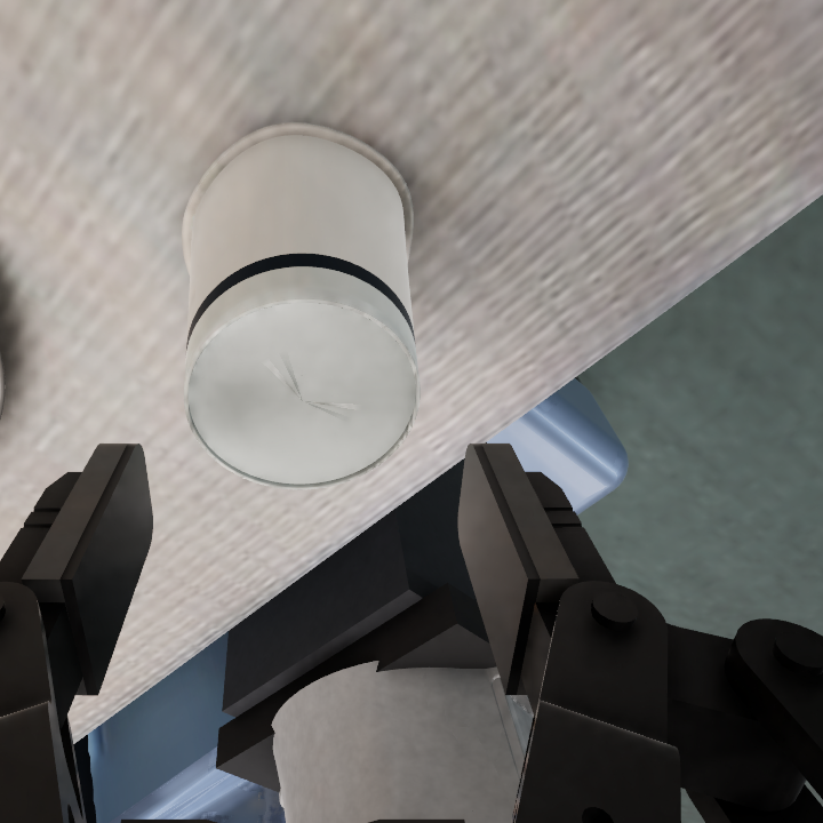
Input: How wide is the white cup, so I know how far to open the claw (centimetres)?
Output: About 5.0 cm
